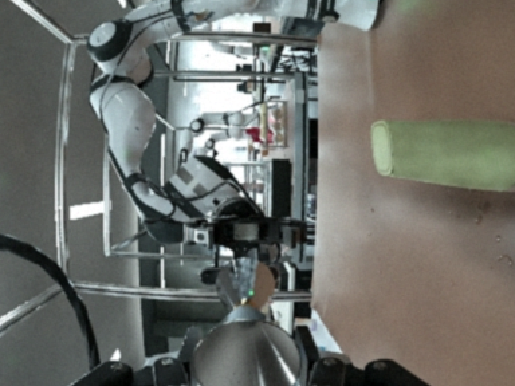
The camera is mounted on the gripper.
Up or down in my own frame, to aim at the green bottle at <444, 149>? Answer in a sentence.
Go up.
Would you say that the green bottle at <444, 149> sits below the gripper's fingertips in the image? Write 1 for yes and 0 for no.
0.
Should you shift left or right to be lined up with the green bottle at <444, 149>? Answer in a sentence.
The answer is right.
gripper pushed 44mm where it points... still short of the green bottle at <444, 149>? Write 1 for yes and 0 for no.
1
